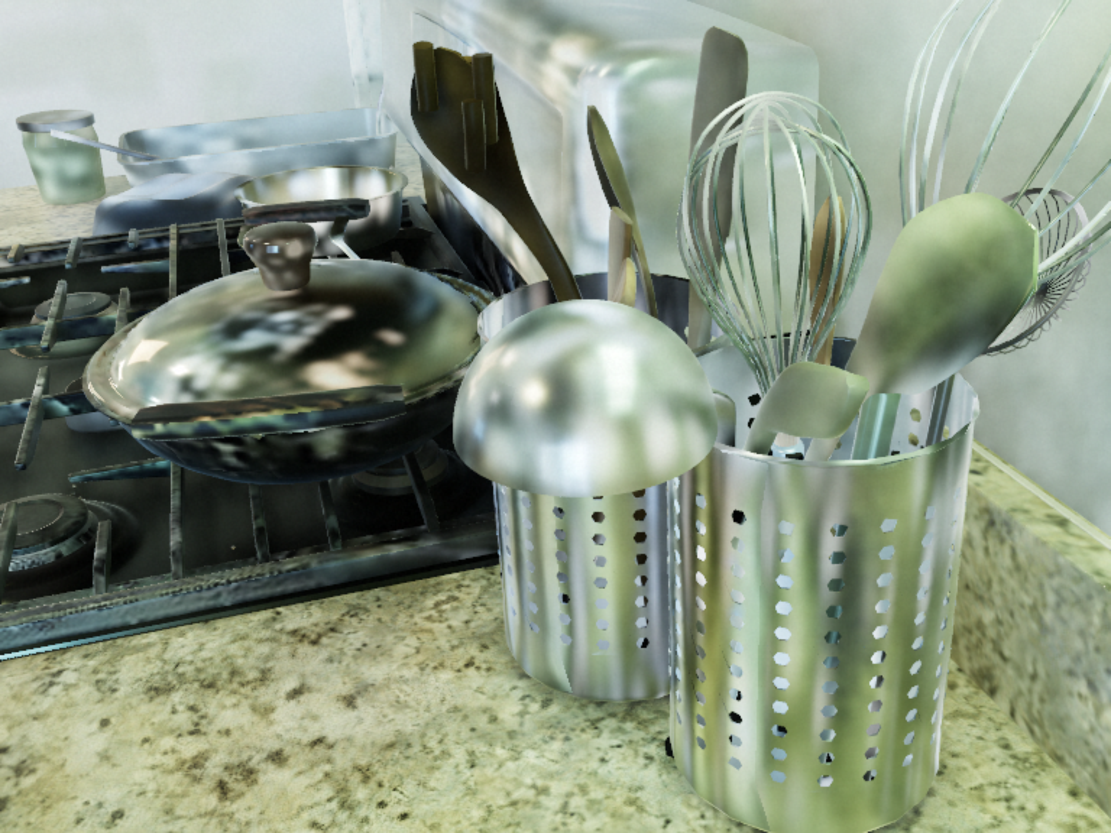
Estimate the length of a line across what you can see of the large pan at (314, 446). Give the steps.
Physical span ≈ 19.5 cm
Edge pixels: (108, 416), (439, 433)
Apparent span = √((439 - 108)² + (433 - 416)²) = 331 px
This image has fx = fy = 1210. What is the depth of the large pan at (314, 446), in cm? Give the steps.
Distance = focal length × physical span / apparent span = 1210 × 19.5 / 331 = 71.3 cm
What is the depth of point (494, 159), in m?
0.601
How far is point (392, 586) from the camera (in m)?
0.697
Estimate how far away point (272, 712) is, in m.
0.599
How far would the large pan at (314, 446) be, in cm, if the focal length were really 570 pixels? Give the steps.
Distance = focal length × physical span / apparent span = 570 × 19.5 / 331 = 33.6 cm
